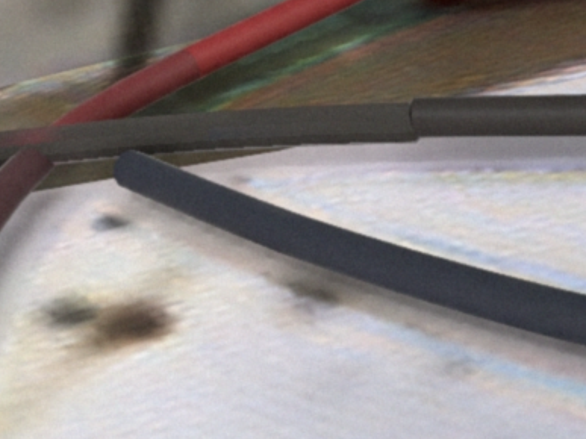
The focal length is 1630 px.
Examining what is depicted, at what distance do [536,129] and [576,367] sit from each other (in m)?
0.05

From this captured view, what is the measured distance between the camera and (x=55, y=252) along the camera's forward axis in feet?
0.82

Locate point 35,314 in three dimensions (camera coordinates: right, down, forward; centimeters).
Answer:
(-3.7, 1.4, 23.3)

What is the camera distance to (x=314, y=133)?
0.828ft

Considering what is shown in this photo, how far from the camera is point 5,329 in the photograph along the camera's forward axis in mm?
230

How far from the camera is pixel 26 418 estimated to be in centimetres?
20.9

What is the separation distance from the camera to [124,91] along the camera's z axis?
275 millimetres

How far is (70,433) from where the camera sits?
20.5cm

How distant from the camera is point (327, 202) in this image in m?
0.25

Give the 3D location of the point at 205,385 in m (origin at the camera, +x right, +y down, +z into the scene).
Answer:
(-0.011, 0.021, 0.211)

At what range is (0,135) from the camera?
0.26 metres

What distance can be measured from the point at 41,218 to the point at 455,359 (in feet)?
0.26

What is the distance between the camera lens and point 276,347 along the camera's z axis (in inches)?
8.54

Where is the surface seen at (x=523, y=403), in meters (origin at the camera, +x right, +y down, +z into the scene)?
(0.027, 0.022, 0.200)
